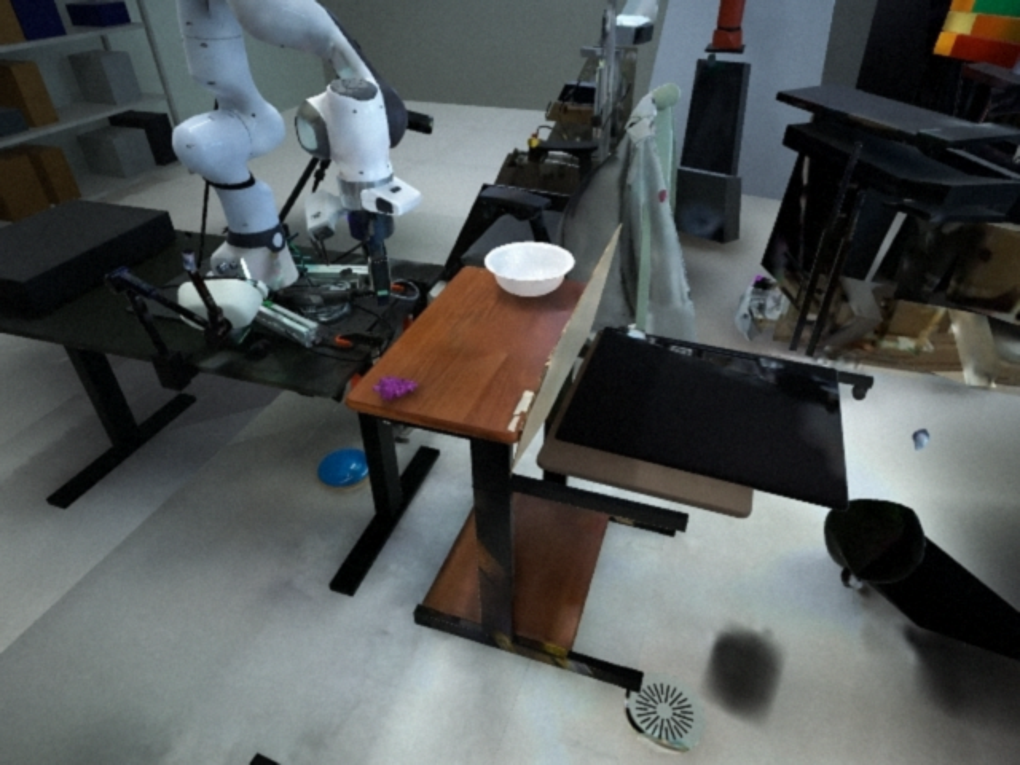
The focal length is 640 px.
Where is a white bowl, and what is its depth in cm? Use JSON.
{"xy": [534, 273], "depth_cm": 156.0}
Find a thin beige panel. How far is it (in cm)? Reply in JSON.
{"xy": [552, 381], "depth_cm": 117.5}
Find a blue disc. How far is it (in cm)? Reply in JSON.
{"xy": [335, 475], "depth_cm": 202.5}
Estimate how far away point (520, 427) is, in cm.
108.3
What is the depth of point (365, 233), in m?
1.029
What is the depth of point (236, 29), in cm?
121.0
